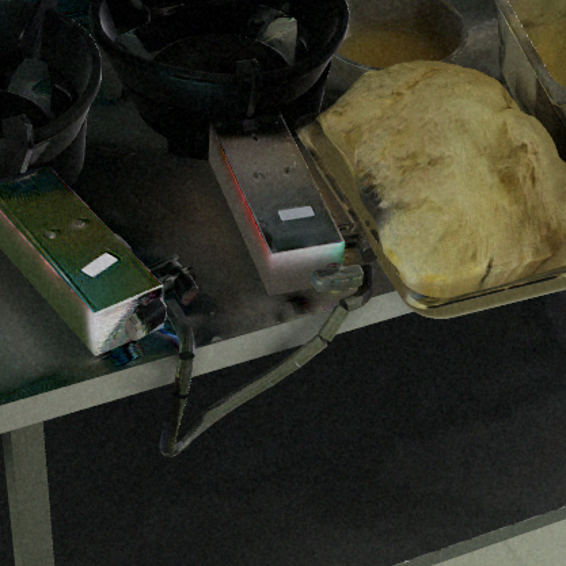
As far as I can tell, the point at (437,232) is 2.0 m from the camera.
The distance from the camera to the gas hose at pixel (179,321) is 2.0 m.
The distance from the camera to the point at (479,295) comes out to 2.0 m.
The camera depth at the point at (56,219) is 2.1 m.
